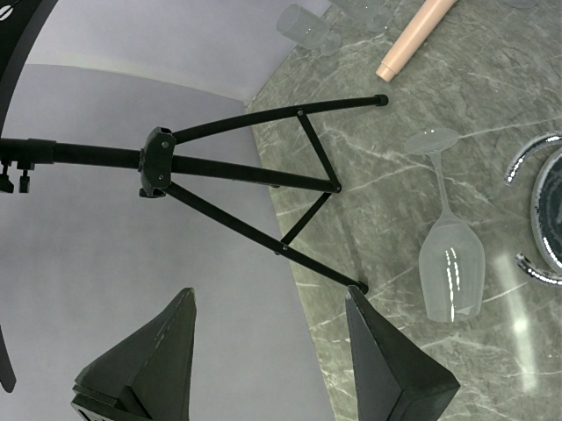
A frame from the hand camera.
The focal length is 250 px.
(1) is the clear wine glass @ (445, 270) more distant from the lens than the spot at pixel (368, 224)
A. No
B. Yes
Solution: A. No
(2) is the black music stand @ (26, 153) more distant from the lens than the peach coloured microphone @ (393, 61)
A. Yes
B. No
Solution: B. No
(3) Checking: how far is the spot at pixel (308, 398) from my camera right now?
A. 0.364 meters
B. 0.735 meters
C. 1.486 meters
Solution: A. 0.364 meters
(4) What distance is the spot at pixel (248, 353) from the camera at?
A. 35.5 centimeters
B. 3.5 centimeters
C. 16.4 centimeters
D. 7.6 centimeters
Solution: A. 35.5 centimeters
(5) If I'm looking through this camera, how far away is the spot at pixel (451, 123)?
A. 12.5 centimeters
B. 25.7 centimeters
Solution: B. 25.7 centimeters
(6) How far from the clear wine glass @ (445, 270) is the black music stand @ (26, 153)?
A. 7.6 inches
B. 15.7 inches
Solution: B. 15.7 inches
